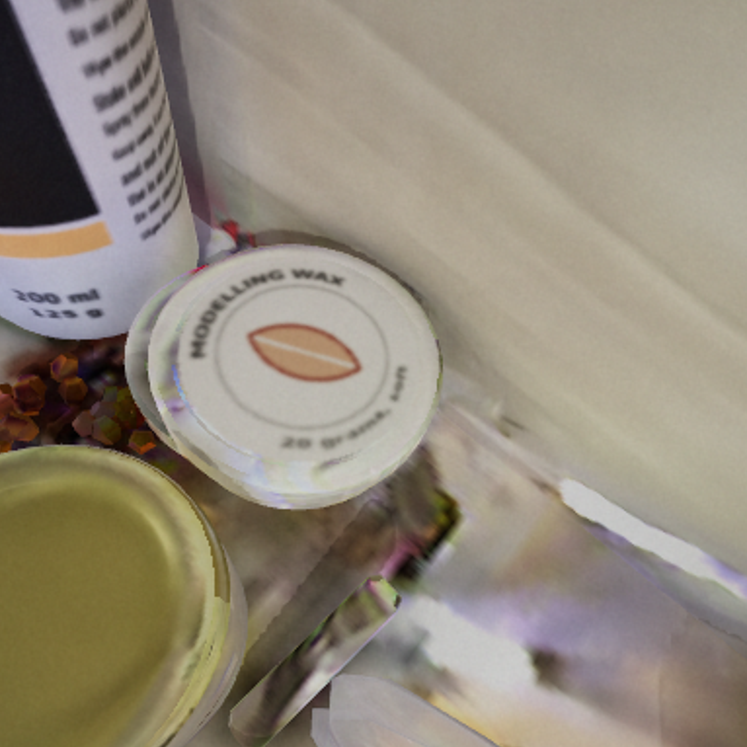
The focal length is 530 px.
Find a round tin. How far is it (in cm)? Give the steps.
Position in the image: (283, 346)
Edge pixels: (196, 273), (393, 470)
Size in pixels = sqrt((393 - 196)^2 + (470 - 273)^2) = 279 px
Physical size: about 5.1 cm
Depth = focal length * physical size / size in pixels = 530 * 5.1 / 279 = 9.7 cm
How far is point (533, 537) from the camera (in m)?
0.127
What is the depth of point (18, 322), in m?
0.122
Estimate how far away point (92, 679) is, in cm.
6.1
